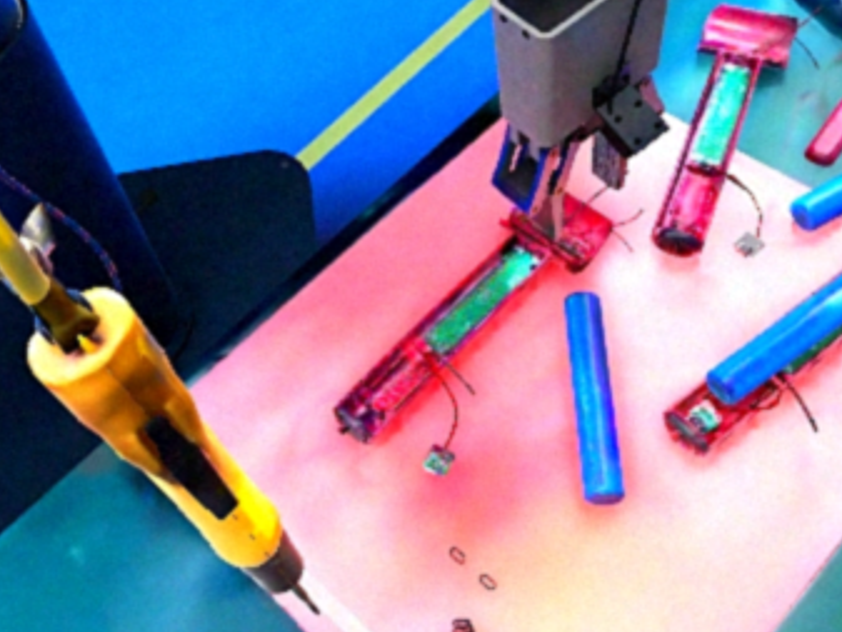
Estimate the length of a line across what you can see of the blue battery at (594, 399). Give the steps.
Physical span ≈ 14.2 cm
Opposite edges: (583, 292), (605, 506)
Apparent span = sqrt((605 - 583)^2 + (506 - 292)^2) = 215 px
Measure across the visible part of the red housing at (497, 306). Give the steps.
Physical span ≈ 23.5 cm
Opposite edges: (369, 444), (591, 207)
Apparent span = sqrt((591 - 369)^2 + (444 - 207)^2) = 325 px
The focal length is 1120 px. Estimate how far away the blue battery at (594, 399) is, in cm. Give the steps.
Depth = focal length * physical span / apparent span = 1120 * 14.2 / 215 = 74.0 cm
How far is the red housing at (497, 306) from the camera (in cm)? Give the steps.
Depth = focal length * physical span / apparent span = 1120 * 23.5 / 325 = 81.0 cm
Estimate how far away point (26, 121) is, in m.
1.090
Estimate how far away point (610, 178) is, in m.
0.739
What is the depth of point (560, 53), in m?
0.575
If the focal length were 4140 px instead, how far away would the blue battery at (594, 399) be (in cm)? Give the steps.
Depth = focal length * physical span / apparent span = 4140 * 14.2 / 215 = 273.4 cm
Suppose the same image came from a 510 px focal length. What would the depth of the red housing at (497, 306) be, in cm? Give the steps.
Depth = focal length * physical span / apparent span = 510 * 23.5 / 325 = 36.9 cm
